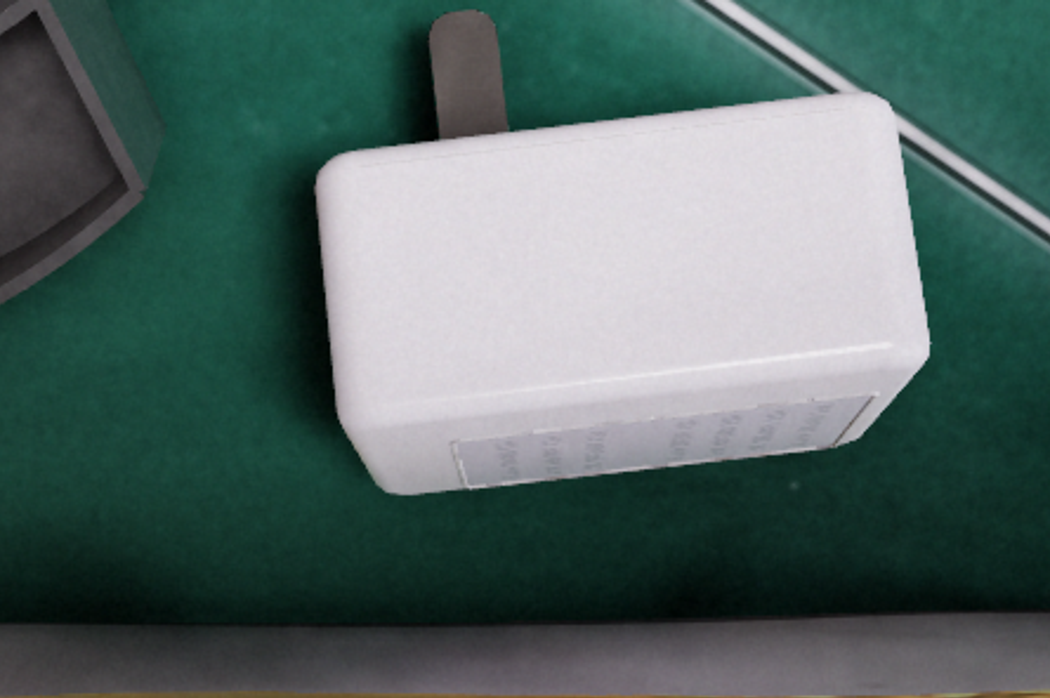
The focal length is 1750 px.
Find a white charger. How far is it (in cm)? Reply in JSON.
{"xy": [517, 321], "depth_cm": 14.2}
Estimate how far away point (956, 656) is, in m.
0.183
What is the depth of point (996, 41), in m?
0.175
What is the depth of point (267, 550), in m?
0.194
